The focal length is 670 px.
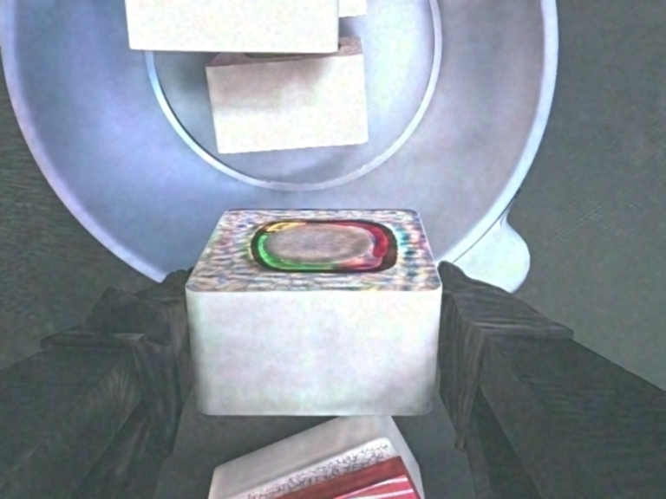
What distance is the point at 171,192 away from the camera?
0.188 metres

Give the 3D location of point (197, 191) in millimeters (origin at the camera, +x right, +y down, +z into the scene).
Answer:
(-39, -17, 193)

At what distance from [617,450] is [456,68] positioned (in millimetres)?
141

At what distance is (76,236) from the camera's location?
0.218 meters

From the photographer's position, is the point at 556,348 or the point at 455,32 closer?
the point at 556,348

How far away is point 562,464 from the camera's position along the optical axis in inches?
2.48

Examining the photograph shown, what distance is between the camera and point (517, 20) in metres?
0.155

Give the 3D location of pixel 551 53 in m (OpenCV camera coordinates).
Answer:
(0.047, -0.042, 0.142)

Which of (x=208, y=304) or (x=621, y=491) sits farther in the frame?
(x=208, y=304)

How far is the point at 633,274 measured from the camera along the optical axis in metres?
0.226

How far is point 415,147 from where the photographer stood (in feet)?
0.638

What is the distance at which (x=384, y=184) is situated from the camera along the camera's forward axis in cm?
19.6

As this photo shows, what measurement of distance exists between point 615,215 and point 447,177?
0.070m

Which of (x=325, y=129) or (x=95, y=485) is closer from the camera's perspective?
(x=95, y=485)

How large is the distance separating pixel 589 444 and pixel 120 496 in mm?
61

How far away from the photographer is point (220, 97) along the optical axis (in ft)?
0.516

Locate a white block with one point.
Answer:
(356, 289)

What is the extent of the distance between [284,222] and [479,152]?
7.3 cm
